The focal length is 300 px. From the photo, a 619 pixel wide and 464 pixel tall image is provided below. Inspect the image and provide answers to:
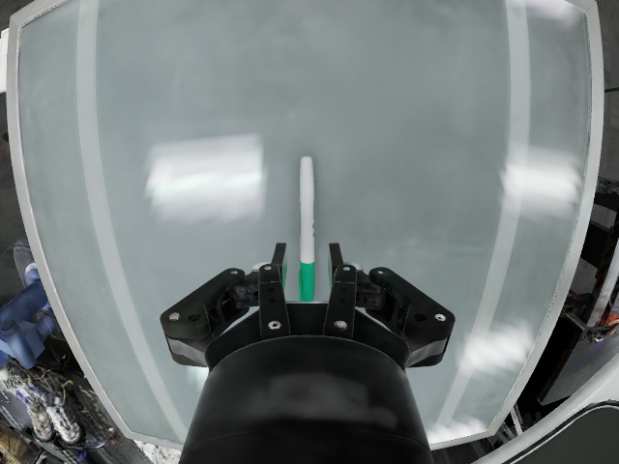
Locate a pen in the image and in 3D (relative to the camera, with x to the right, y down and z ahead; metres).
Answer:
(304, 241), at (-0.004, 0.007, 0.241)

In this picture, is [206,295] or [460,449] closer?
[206,295]

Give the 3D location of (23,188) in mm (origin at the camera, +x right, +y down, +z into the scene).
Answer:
(-320, -49, 232)

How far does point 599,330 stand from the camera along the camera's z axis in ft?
0.96

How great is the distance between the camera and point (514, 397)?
34.6 cm

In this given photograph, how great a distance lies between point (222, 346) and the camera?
11.2 centimetres

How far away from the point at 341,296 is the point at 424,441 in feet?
0.26

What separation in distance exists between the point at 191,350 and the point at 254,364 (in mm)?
62

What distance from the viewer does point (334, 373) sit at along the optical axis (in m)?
0.07

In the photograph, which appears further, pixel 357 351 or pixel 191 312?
pixel 191 312

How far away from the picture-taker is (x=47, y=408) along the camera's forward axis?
0.96 meters

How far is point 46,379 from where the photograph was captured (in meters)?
1.12

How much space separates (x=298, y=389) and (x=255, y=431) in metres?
0.01

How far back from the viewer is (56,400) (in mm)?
1046

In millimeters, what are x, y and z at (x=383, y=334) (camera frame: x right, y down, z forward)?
(31, 43, 118)

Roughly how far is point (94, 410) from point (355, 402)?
1.91 metres

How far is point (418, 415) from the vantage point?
0.07 meters

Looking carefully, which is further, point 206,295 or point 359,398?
point 206,295
